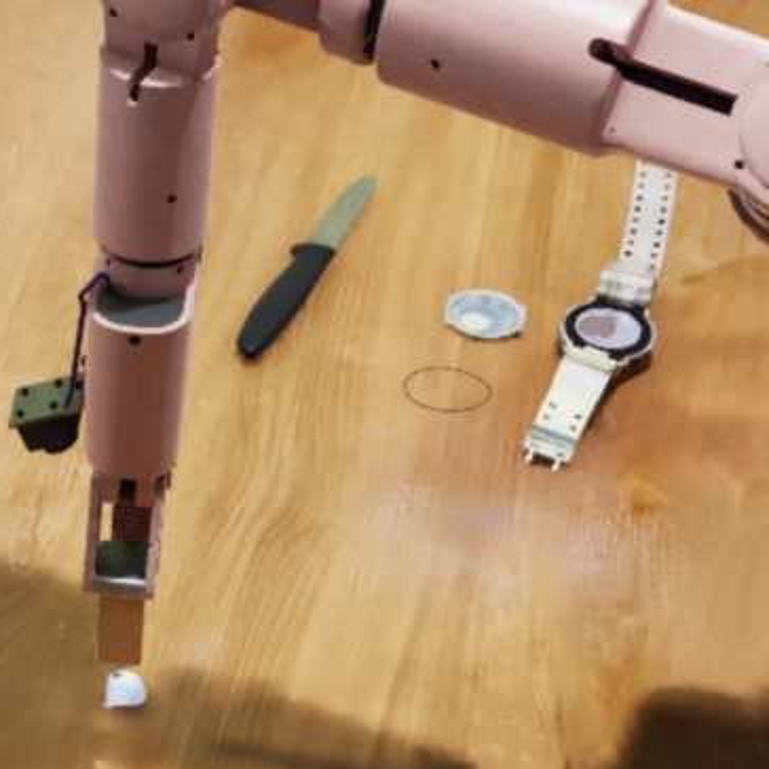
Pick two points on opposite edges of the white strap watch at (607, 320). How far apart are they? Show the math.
Physical size ~ 5.0 cm
Opposite edges: (574, 304), (654, 343)
Apparent size = sqrt((654 - 574)**2 + (343 - 304)**2) = 89 px
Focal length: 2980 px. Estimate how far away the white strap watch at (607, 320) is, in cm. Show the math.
Depth = focal length * physical size / apparent size = 2980 * 5.0 / 89 = 167.4 cm
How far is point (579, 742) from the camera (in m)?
1.392
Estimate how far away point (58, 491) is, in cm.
152.1
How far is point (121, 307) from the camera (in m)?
1.229
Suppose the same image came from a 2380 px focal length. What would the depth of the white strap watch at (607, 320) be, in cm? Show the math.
Depth = focal length * physical size / apparent size = 2380 * 5.0 / 89 = 133.7 cm
